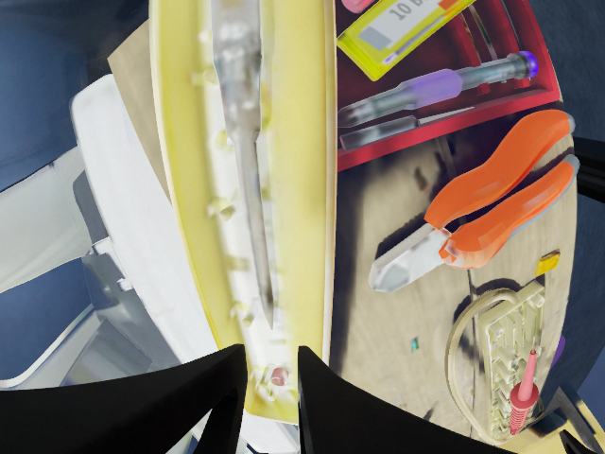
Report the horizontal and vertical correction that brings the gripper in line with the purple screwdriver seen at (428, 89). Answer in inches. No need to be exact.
2 in to the right and 4 in up in the gripper's frame.
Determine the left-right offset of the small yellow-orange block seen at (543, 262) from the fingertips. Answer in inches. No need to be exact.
7 in to the right to line up with the small yellow-orange block seen at (543, 262).
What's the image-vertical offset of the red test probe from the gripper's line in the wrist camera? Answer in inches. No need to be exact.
Move 4 in down.
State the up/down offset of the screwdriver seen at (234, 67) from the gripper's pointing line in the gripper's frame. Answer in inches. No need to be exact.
Should be 4 in up.
